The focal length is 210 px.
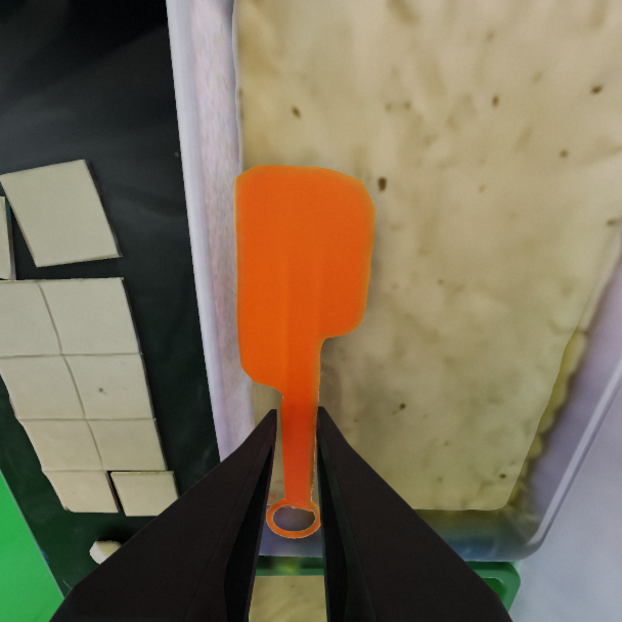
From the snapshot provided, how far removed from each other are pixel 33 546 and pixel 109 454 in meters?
0.921

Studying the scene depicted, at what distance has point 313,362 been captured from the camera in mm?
93

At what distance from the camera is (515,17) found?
8.0 cm

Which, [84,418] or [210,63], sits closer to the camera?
[210,63]

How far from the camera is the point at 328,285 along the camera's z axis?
0.272 ft

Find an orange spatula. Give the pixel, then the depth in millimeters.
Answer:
(330,227), 77 millimeters

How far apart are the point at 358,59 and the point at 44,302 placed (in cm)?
22.2

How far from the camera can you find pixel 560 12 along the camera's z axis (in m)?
0.080

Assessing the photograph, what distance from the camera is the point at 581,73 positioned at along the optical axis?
0.090 m

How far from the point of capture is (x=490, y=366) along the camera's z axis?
13.7 cm

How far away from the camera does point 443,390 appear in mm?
142

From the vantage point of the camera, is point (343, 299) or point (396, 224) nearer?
point (343, 299)

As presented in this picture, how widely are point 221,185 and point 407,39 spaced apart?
97mm

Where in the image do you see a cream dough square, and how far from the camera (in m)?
(124,454), 0.170 m

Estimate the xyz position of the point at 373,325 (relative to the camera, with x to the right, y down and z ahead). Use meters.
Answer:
(0.038, 0.009, 0.128)

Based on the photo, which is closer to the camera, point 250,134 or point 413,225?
point 250,134

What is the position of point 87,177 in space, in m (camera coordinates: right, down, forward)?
(-0.124, -0.074, 0.111)

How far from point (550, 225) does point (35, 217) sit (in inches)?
11.17

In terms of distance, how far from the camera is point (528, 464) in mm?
146
